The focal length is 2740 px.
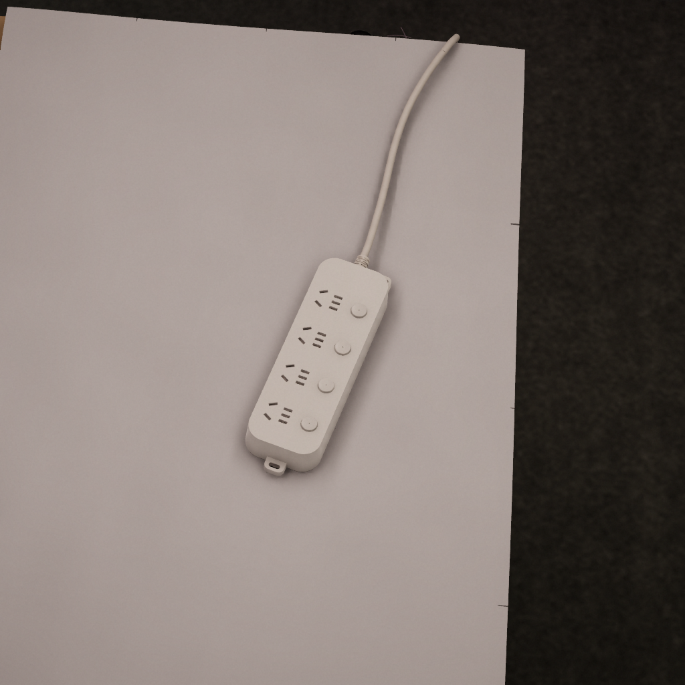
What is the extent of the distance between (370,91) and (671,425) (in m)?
0.76

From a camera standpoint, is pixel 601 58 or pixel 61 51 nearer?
pixel 61 51

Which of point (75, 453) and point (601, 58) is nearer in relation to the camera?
point (75, 453)

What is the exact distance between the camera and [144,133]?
257.9 centimetres

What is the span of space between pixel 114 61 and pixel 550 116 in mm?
929

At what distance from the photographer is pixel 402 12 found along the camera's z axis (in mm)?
3487

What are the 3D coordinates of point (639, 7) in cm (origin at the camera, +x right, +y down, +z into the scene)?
(38.0, -42.9, 351.3)

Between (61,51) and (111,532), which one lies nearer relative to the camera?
(111,532)

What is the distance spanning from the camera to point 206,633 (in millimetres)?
2320

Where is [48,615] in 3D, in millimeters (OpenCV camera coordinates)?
(-249, 231, 2319)

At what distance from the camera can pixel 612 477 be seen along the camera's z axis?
3159 millimetres

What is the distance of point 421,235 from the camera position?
8.333 ft

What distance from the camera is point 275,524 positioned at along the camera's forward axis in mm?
2377

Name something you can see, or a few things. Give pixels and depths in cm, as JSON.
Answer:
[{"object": "white power strip", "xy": [300, 437], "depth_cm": 238.7}]

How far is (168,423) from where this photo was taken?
7.946 ft

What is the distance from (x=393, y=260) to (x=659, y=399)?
2.549ft

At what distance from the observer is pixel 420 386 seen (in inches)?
96.76

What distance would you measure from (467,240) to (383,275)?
0.303 feet
